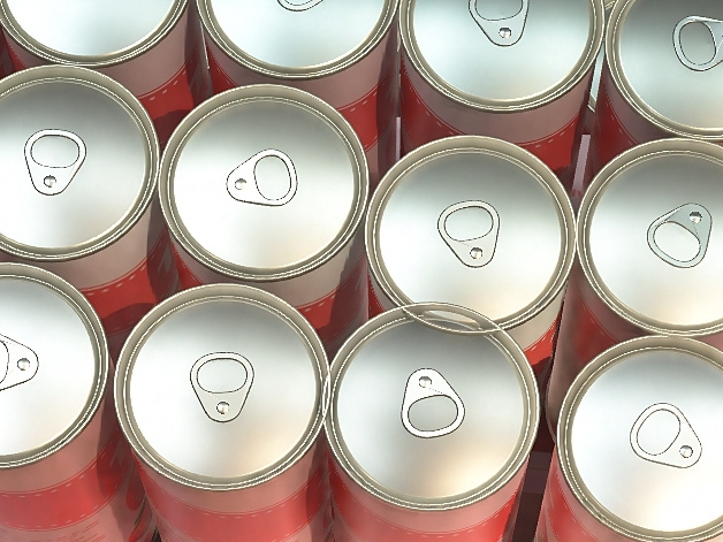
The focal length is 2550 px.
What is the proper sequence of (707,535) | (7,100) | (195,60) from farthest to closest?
(195,60), (7,100), (707,535)

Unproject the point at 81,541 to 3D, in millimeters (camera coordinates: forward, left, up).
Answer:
(1048, 115, -111)

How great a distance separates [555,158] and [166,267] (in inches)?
6.51

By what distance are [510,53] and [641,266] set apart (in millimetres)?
99

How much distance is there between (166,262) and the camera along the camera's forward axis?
103.3 cm

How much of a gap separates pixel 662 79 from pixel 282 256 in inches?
6.36

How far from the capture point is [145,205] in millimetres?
959

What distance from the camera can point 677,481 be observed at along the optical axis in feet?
3.03

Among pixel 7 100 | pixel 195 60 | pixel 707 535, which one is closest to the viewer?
pixel 707 535

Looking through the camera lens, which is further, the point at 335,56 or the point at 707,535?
the point at 335,56

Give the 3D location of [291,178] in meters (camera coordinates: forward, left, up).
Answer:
(0.962, 0.026, 0.035)

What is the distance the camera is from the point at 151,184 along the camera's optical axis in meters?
0.96

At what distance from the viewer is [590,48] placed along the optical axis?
0.99 metres

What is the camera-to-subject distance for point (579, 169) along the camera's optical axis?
1198 millimetres

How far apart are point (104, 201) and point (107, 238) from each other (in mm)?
14

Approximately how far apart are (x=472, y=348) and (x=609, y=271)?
0.197ft

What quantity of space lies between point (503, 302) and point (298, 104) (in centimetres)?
11.2

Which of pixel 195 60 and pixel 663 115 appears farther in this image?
pixel 195 60

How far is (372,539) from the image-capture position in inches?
39.01

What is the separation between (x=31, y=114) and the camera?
973 mm

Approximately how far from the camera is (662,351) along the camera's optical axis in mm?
943

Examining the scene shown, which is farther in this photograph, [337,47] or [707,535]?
[337,47]

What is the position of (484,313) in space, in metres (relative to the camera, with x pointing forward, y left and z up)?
(0.948, -0.046, -0.016)
